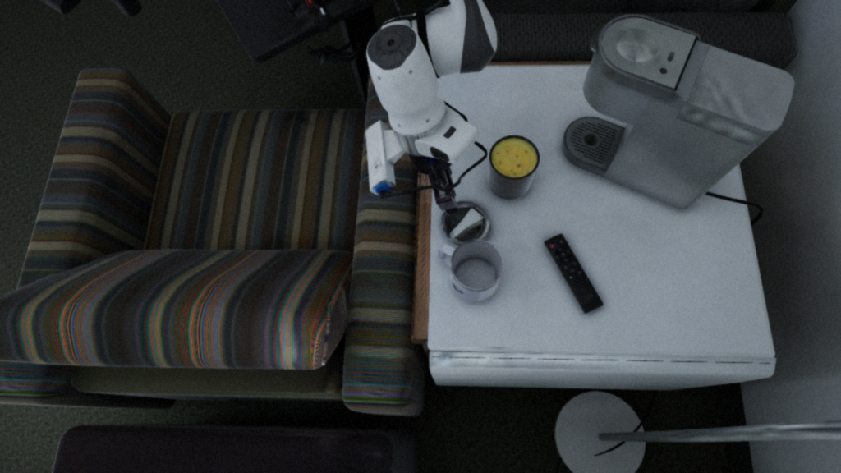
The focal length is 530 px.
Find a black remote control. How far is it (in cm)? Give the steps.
Pixel: (580, 291)
Endpoints: (552, 237), (594, 309)
Size in the image = √((594 − 552)² + (309 − 237)²) = 83 px
True size ≈ 15.1 cm
Depth = focal length × true size ÷ size in the image = 530 × 15.1 ÷ 83 = 96.4 cm
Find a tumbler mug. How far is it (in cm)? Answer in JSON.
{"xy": [471, 277], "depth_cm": 98.6}
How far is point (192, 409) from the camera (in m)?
1.604
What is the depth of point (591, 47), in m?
0.797
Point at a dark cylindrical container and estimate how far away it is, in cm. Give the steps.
Pixel: (517, 167)
Endpoints: (510, 199), (516, 135)
Size in the image = √((516 − 510)² + (199 − 135)²) = 64 px
True size ≈ 12.5 cm
Depth = focal length × true size ÷ size in the image = 530 × 12.5 ÷ 64 = 103.5 cm
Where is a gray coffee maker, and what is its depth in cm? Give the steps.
Pixel: (707, 125)
Endpoints: (584, 78), (754, 148)
Size in the image = √((754 − 584)² + (148 − 78)²) = 184 px
True size ≈ 26.9 cm
Depth = focal length × true size ÷ size in the image = 530 × 26.9 ÷ 184 = 77.5 cm
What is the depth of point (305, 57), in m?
2.007
